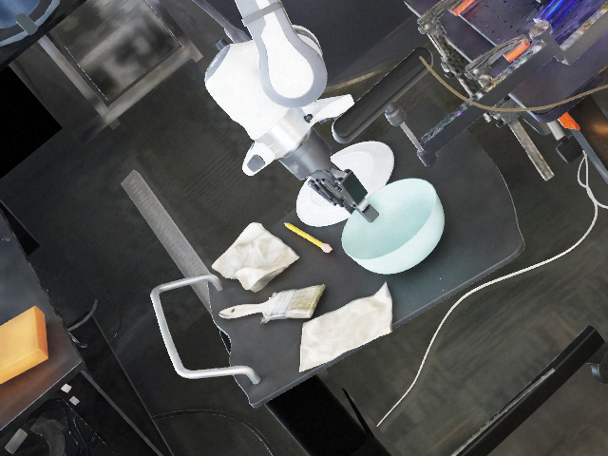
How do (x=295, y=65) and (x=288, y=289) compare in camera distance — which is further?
(x=288, y=289)

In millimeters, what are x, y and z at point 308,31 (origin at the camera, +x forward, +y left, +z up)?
(3432, -7, 305)

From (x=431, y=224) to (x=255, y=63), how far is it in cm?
37.1

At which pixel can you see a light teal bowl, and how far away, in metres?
[397,246], 3.505 metres

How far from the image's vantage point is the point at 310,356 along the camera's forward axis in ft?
11.264

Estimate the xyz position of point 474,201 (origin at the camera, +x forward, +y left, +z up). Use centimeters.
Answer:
(347.9, -26.9, 4.1)

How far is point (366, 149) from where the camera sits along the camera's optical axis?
3.744 metres

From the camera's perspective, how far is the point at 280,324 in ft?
11.625

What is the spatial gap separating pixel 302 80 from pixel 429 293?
382 mm

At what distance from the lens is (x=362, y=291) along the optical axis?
3.481 m

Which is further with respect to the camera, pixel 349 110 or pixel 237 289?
pixel 237 289

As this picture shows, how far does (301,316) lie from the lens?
11.526 feet

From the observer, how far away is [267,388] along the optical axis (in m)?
3.444

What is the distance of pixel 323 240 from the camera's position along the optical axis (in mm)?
3641

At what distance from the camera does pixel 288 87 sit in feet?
10.886

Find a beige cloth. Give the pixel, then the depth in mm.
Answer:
[370,314], 3418 mm

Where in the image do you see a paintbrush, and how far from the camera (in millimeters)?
[271,310], 3564 millimeters

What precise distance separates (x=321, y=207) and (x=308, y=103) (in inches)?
14.75

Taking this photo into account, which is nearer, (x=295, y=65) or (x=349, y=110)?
(x=349, y=110)

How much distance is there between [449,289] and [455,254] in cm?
7.7
